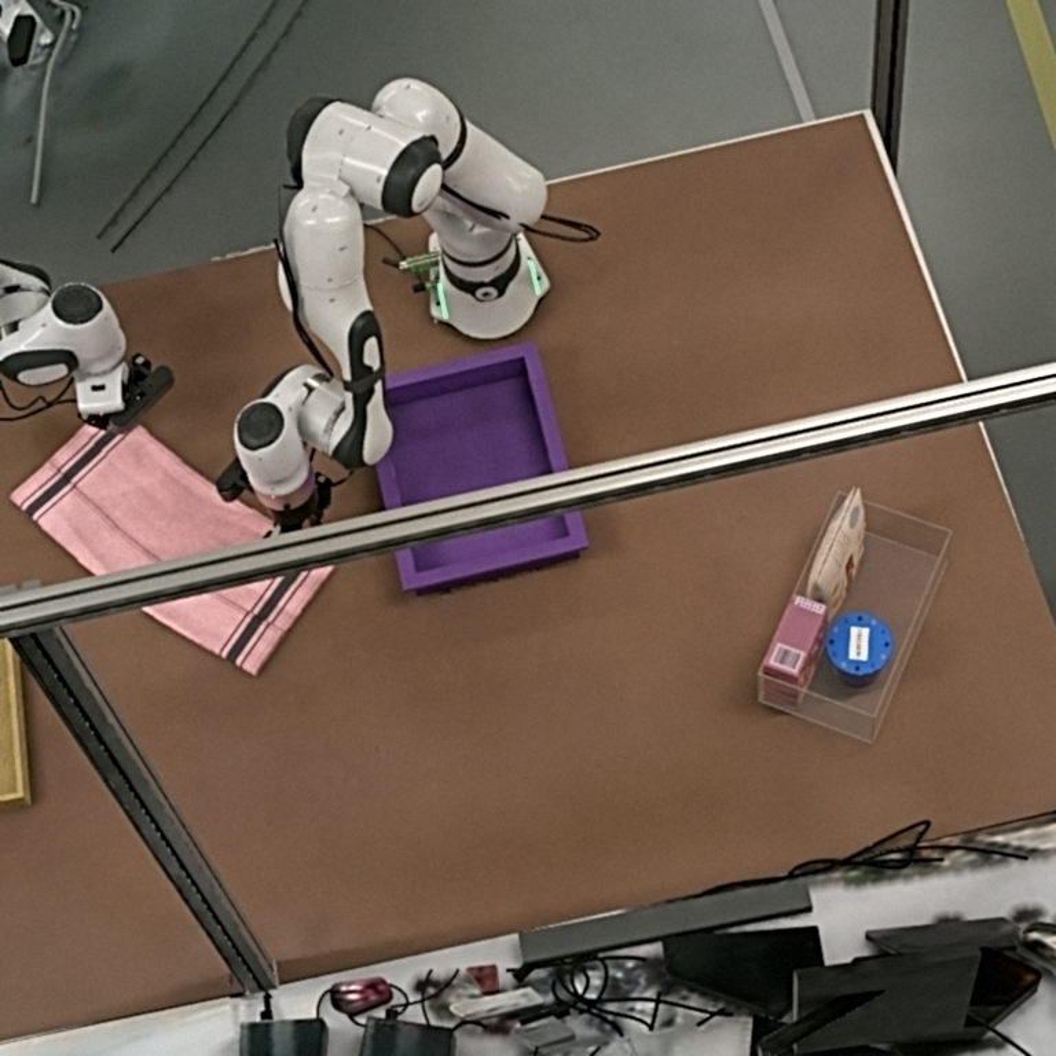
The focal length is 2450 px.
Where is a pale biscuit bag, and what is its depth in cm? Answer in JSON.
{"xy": [844, 554], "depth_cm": 344.6}
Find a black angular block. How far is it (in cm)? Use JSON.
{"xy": [743, 968], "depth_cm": 328.3}
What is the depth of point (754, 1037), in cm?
326.1
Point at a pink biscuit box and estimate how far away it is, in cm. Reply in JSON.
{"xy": [800, 633], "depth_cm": 339.1}
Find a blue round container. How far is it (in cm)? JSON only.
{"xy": [861, 657], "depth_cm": 341.0}
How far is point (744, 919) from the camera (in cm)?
332.5
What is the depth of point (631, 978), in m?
3.329
